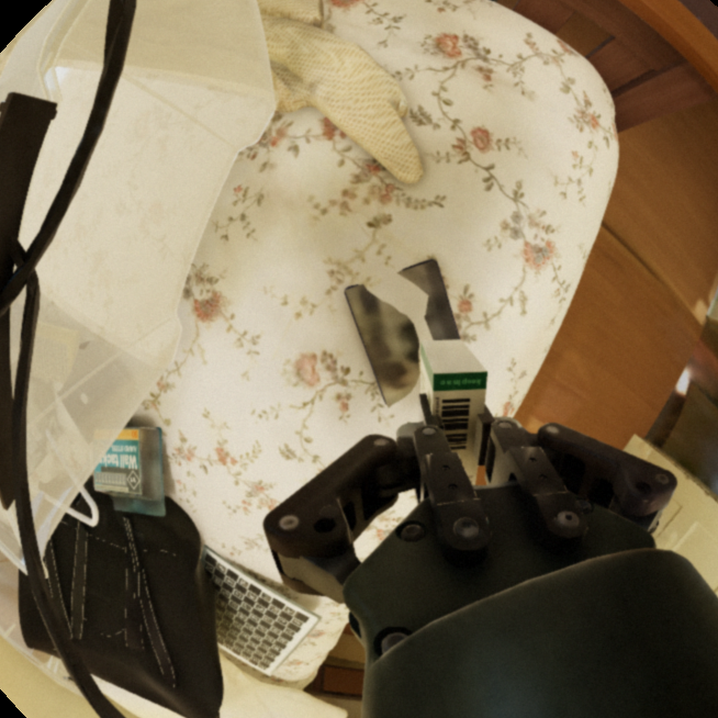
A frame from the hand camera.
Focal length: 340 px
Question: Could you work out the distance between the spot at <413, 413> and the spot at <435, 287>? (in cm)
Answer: 12.0 cm

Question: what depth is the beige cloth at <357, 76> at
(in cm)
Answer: 21.9 cm

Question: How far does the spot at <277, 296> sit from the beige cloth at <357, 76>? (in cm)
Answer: 21.3 cm

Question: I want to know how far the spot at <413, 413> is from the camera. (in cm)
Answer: 32.0 cm

